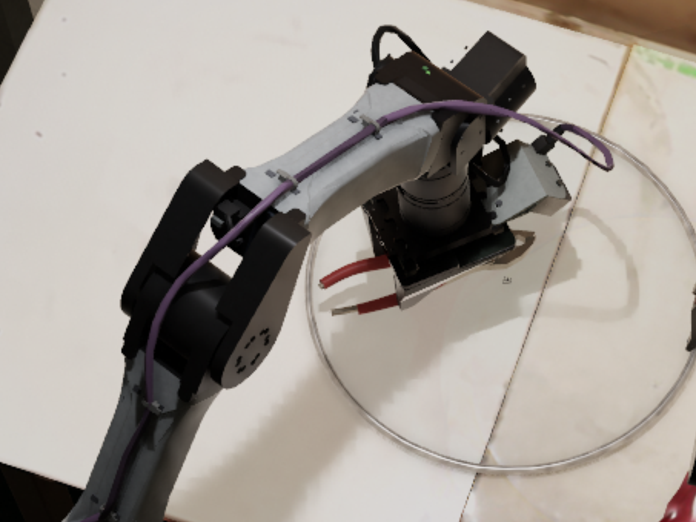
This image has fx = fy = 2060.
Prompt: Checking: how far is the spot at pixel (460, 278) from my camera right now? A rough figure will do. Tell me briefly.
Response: In this image, the depth of the spot at pixel (460, 278) is roughly 6 ft.

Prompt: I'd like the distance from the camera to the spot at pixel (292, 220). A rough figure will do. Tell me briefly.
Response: The depth of the spot at pixel (292, 220) is 4 ft.

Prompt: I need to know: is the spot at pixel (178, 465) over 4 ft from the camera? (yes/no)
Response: Yes.

